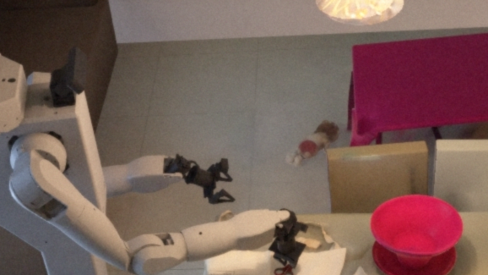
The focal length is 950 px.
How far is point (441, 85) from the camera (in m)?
4.185
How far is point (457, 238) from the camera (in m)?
2.870
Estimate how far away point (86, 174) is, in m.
2.752
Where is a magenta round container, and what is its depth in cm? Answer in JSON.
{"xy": [414, 222], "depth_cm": 303.6}
